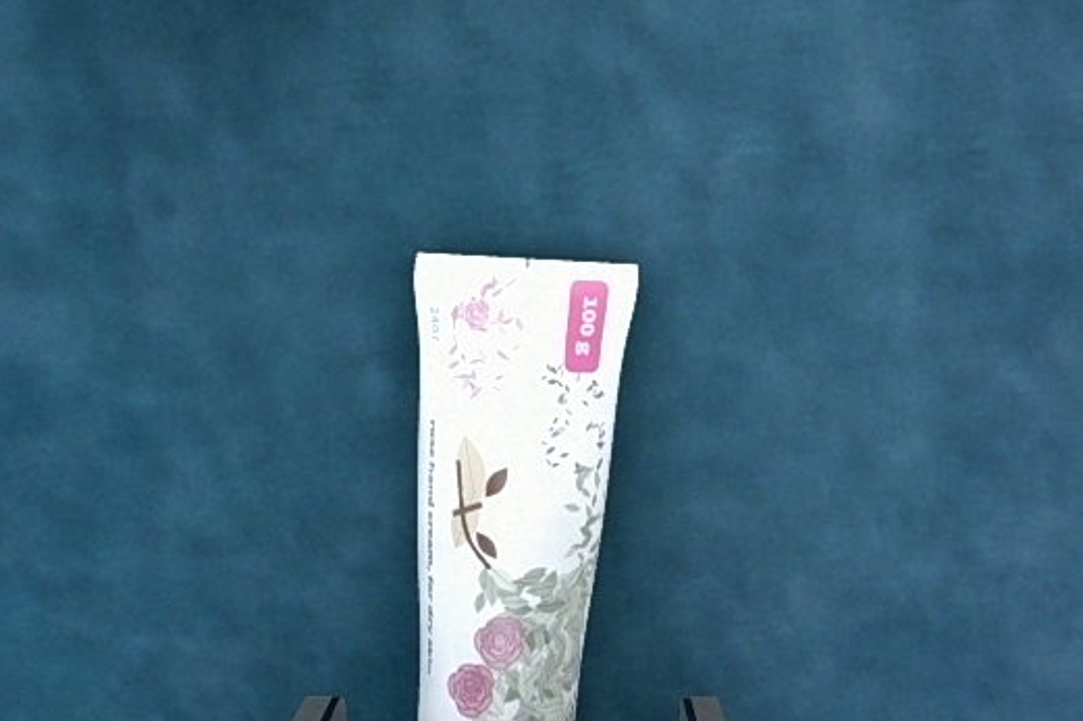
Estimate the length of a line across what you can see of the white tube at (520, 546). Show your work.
Real size ≈ 4.2 cm
Edge pixels: (418, 546), (598, 546)
Apparent size = 598 - 418 = 180 px
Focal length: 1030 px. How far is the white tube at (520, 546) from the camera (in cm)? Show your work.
Distance from the camera = focal length · real size / apparent size = 1030 · 4.2 / 180 = 24.0 cm
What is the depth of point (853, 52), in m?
0.245
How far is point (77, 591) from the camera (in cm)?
26.6
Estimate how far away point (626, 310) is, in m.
0.245
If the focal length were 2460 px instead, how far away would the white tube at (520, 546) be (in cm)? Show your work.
Distance from the camera = focal length · real size / apparent size = 2460 · 4.2 / 180 = 57.4 cm
